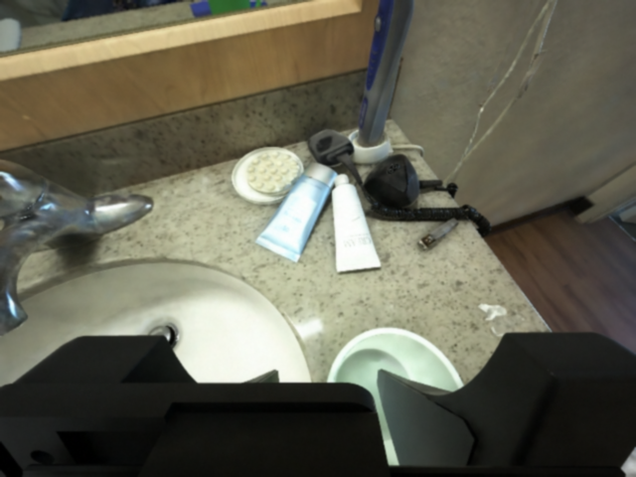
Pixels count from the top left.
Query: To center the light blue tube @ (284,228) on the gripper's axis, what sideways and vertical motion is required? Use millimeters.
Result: left by 45 mm / up by 42 mm
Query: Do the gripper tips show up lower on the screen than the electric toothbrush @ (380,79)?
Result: yes
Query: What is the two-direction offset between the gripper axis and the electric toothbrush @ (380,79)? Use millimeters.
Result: right by 53 mm / up by 188 mm
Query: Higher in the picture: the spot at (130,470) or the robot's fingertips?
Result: the robot's fingertips
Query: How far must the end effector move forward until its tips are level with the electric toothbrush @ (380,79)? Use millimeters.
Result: 173 mm
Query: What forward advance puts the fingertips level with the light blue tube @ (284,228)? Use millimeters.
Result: 151 mm
